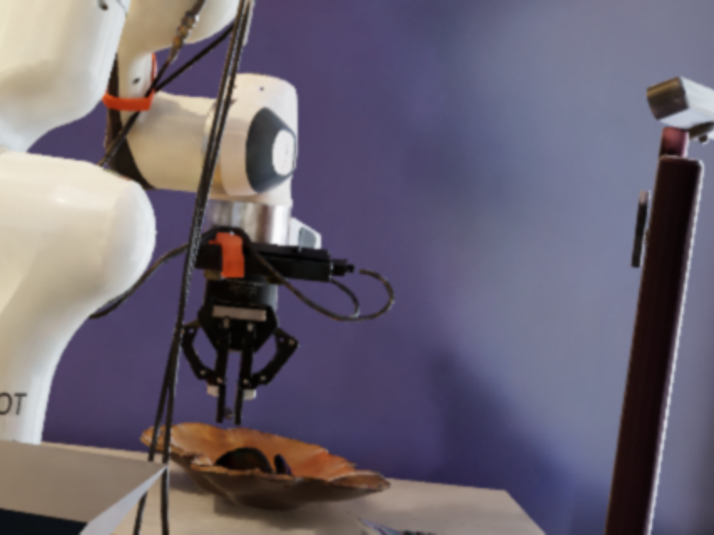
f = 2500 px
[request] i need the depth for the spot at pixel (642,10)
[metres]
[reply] Depth: 3.00 meters.
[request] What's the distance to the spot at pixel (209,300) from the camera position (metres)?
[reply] That's 2.58 meters.
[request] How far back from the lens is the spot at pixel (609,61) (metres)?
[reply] The camera is 3.00 meters from the spot at pixel (609,61).
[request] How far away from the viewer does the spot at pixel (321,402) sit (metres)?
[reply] That's 2.99 meters.
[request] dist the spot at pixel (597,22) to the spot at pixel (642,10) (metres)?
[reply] Best guess: 0.06 meters.
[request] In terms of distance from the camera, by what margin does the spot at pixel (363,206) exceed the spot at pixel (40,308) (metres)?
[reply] It's 1.01 meters deeper.
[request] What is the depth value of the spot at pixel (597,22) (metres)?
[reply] Looks like 2.99 meters.
